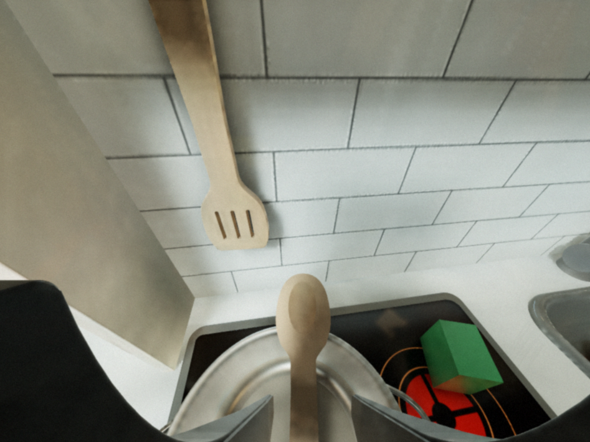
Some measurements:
- State the distance between the gripper fingertips and the green block. Measure in inches.
- 4.3 inches.
- What is the Euclidean distance from the gripper fingertips to the wooden spoon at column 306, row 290 in inches?
- 2.4 inches.
- Tell me if the tool tip is pointed at point column 363, row 387 with no more than 0.67 inches of miss. Write 1 for yes and 0 for no.
- 0
- how far r the fingers from point column 361, row 385
Measure in inches.
- 2.0 inches.
- What side-to-side motion aligns the claw with point column 321, row 226 in inches?
- Right 0.5 inches.
- Homework: given the wrist camera view, must the robot's hand move up or down to point directly at point column 321, row 226?
- Up.
- Point column 363, row 387 is how far from the camera in inches?
- 5.1 inches.
